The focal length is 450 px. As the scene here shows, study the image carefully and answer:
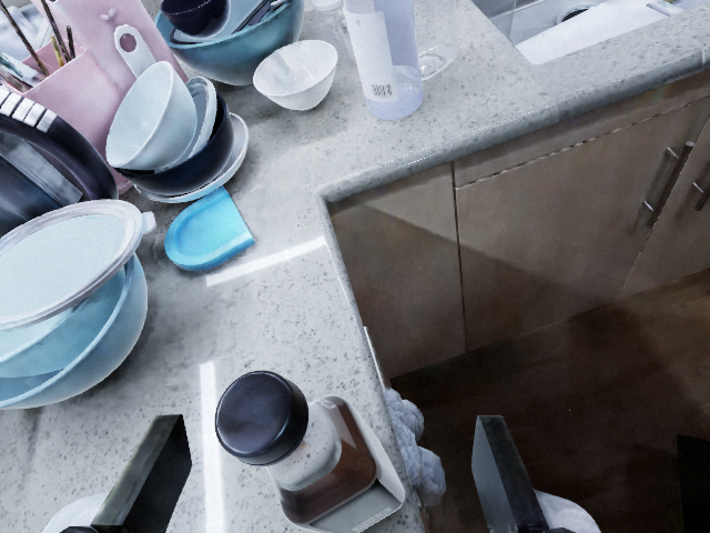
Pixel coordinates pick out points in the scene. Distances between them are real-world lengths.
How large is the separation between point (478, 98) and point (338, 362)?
408mm

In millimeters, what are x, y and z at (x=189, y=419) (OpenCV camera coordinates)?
(-165, 152, 443)

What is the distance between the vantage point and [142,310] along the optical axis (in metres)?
0.462

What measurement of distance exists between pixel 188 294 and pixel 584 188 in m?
0.650

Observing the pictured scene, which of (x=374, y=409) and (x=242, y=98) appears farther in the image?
(x=242, y=98)

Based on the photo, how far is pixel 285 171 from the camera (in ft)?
2.019

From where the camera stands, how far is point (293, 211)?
0.570 meters

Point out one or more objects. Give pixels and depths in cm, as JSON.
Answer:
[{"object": "blue dustpan-like scraper", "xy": [217, 217], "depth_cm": 59.2}, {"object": "door", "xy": [578, 213], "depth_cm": 81.2}, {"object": "light blue bowl", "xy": [154, 117], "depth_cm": 63.3}]

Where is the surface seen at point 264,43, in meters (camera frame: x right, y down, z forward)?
(-0.135, -0.332, 0.667)

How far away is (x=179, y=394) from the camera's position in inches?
18.15

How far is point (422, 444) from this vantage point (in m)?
1.193

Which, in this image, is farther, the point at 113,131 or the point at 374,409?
the point at 113,131

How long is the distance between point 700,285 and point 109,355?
146.3cm

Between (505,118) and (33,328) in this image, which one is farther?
(505,118)

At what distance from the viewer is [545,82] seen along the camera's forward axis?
1.946 feet

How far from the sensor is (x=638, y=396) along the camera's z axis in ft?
3.728

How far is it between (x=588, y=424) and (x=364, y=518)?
3.371ft

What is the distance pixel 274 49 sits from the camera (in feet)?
2.260
